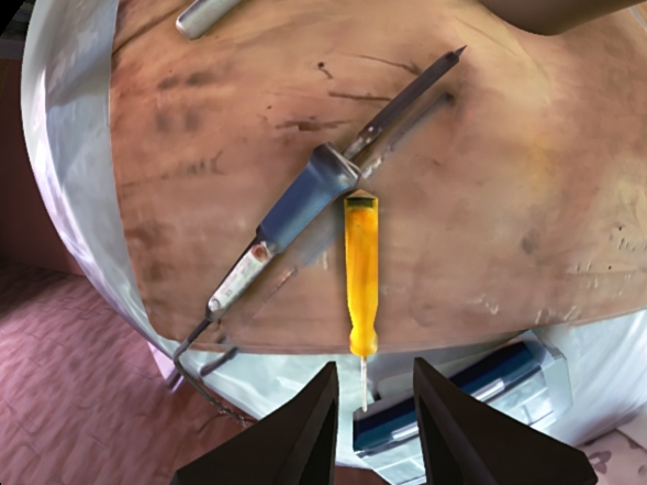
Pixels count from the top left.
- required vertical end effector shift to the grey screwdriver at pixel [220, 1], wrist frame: Up: 17.6 cm.
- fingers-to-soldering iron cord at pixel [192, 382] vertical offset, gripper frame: Down: 10.5 cm.
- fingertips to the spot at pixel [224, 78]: Left: 8.7 cm / up: 13.1 cm / forward: 7.8 cm.
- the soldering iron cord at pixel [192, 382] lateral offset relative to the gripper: Left: 16.2 cm.
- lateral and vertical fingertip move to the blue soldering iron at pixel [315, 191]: Left: 2.8 cm / up: 6.1 cm.
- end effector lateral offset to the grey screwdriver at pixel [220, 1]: Left: 8.4 cm.
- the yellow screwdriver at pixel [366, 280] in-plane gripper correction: Left: 0.3 cm / up: 1.1 cm.
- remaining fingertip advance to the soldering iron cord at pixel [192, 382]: 8.3 cm.
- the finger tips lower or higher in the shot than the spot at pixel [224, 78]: Lower.
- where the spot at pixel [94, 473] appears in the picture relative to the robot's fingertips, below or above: Below.
